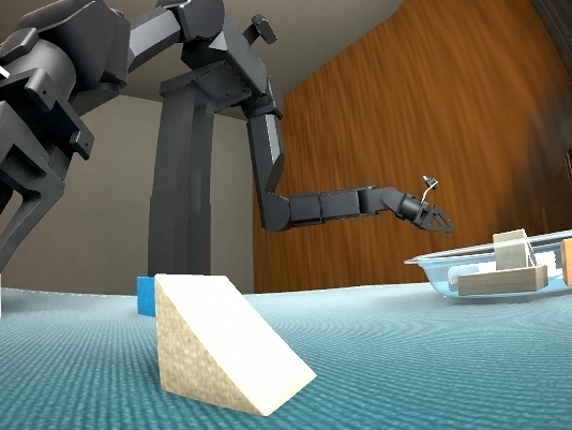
Find the distance between the clear bowl near (510, 267) and the camera. [inches]
5.4
how far away is the plain wood triangle block near (212, 345) from the camera in this shot
[inches]
2.3
Q: distance between the clear bowl near (510, 267) and the plain wood triangle block near (212, 345)? [inches]
6.2
Where along the depth axis is point (131, 401), counting from the camera? [inches]
2.0
Seen from the camera, which is farther off, point (43, 31) or point (529, 332)?
point (43, 31)
